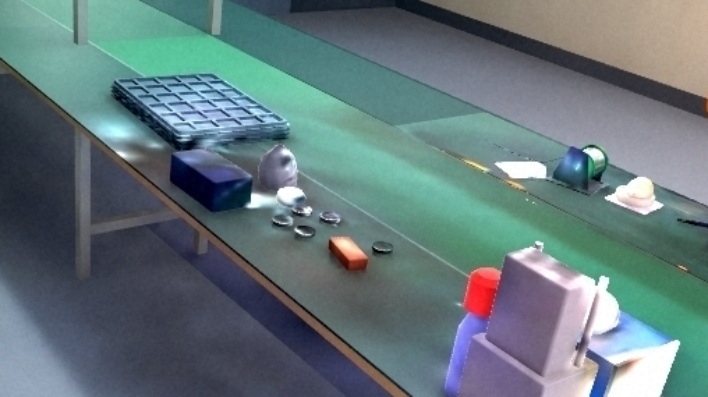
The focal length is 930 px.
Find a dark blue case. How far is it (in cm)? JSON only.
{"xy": [205, 181], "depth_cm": 166.8}
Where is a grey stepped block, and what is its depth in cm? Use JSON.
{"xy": [531, 341], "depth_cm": 107.7}
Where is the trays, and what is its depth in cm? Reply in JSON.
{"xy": [154, 102], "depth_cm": 209.2}
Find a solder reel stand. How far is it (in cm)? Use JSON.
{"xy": [583, 178], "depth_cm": 193.3}
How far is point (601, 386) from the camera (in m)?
1.173
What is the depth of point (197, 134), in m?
1.937
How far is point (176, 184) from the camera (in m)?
1.761
